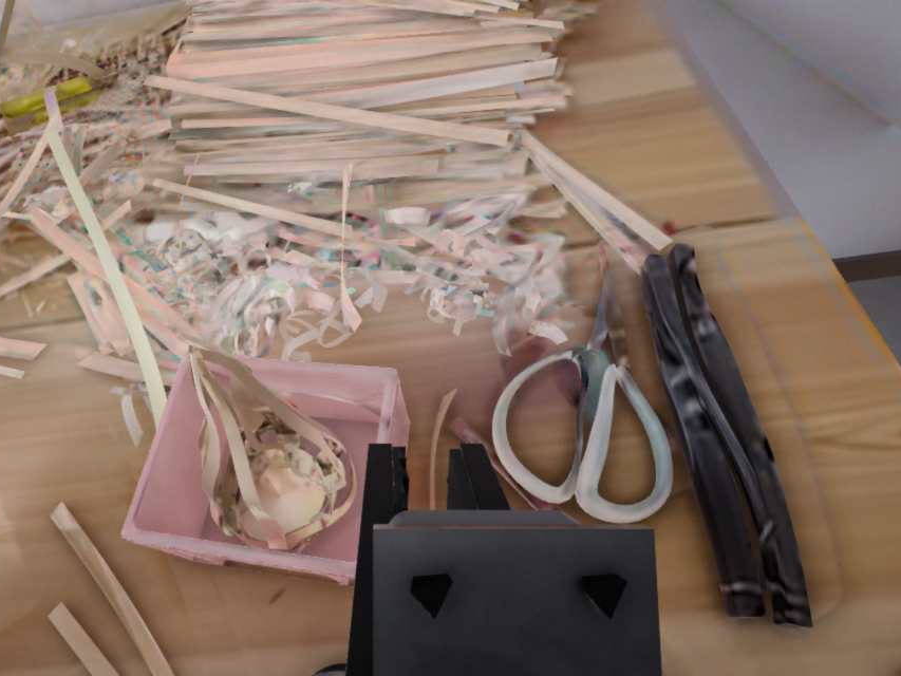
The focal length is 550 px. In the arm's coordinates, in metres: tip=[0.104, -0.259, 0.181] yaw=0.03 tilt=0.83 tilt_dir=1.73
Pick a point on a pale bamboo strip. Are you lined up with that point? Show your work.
Pale bamboo strip: at (102, 669)
Where the gripper would land if it went straight down: (442, 557)
Error right in the picture: about -0.165 m
Error up in the picture: about -0.048 m
Picture right, in the arm's axes = (cos(yaw), sin(yaw)) = (cos(0.03), sin(0.03)) = (1.000, 0.030)
Picture up, in the arm's axes = (-sin(yaw), cos(yaw)) = (-0.030, 1.000)
Move = error right * picture right + error up * picture up = -0.165 * (1.000, 0.030) + (-0.048) * (-0.030, 1.000) = (-0.164, -0.053) m
Target = tip + move = (0.104, -0.259) + (-0.164, -0.053) = (-0.060, -0.312) m
Distance to move = sqrt((-0.164)^2 + (-0.053)^2) = 0.172 m
Lined up (within 0.02 m)? 0.172 >= 0.02, so no
